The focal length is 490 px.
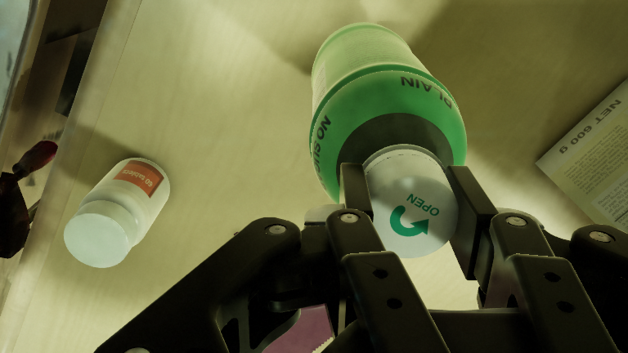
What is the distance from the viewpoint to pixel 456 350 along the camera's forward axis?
8.7 centimetres

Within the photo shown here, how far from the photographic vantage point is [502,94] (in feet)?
1.247

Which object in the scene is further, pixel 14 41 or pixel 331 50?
pixel 14 41

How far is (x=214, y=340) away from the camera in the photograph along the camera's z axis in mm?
85

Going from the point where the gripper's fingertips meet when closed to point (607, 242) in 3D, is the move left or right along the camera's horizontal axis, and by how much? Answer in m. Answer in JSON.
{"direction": "right", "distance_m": 0.040}

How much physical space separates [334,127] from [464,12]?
0.725 ft

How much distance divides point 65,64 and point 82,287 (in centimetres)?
85.2

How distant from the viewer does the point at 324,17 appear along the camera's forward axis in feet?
1.177

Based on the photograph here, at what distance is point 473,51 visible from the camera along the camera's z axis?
367 mm

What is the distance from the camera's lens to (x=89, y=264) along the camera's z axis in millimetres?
341

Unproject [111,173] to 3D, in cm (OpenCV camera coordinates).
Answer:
(-15.6, -0.2, 37.7)

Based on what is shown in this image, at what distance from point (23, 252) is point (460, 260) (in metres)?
0.444

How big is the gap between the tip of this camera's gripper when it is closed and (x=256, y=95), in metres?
0.235

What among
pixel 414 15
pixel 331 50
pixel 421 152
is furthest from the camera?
pixel 414 15

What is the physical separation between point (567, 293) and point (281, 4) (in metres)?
0.310

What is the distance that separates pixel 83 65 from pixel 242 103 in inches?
32.11

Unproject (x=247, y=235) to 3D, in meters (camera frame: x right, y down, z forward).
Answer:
(-0.016, 0.014, 0.117)

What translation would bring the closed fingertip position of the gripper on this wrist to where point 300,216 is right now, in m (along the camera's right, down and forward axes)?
(-0.042, 0.031, 0.256)

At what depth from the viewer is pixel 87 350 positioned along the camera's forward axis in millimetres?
495

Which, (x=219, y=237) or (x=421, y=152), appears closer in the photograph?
(x=421, y=152)

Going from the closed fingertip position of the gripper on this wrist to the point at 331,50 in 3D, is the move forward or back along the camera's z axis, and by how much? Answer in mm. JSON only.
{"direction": "forward", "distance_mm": 108}

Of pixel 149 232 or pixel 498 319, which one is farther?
pixel 149 232

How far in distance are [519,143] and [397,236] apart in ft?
0.931

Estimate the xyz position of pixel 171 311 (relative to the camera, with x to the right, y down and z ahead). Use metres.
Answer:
(-0.027, 0.025, 0.092)

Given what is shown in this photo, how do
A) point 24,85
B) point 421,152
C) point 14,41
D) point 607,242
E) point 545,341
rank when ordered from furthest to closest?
point 24,85 > point 14,41 > point 421,152 > point 607,242 > point 545,341

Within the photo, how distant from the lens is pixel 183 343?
0.084m

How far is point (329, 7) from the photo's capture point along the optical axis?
0.356m
